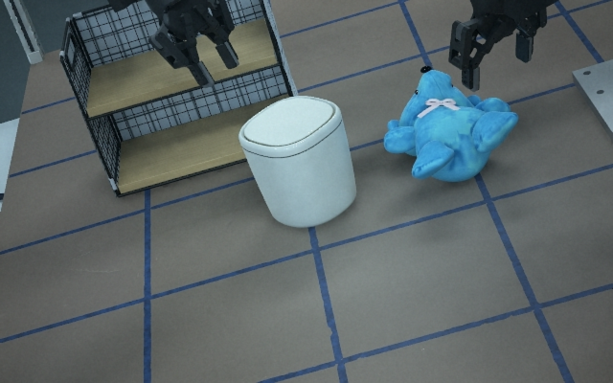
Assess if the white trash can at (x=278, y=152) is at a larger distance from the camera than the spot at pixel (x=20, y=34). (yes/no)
No
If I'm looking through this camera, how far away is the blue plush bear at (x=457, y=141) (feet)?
5.6 feet
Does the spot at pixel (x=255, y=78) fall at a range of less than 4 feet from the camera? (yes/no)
No
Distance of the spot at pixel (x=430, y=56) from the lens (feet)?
6.9 feet
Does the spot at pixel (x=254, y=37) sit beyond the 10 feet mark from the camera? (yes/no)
No
